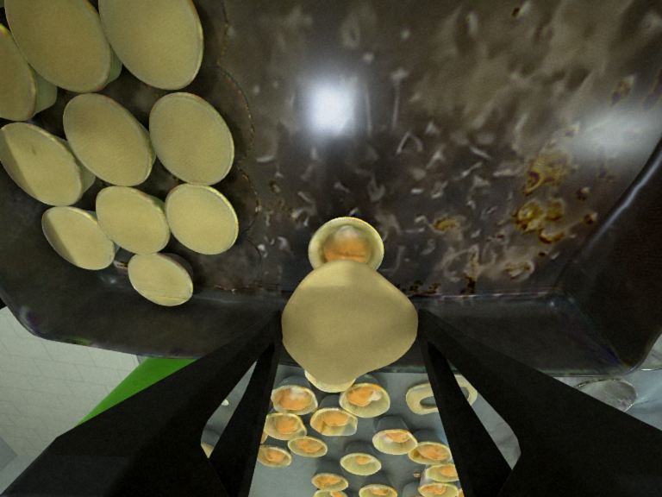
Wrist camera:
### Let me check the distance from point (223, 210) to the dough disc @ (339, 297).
~10.4 centimetres

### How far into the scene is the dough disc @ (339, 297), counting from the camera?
~10.3 centimetres

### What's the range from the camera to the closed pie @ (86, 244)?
~16.7 centimetres

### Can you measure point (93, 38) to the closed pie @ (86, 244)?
~13.3 centimetres

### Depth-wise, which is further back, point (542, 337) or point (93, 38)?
point (542, 337)

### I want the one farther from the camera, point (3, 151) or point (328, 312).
point (3, 151)

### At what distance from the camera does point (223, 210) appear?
~15.2 centimetres

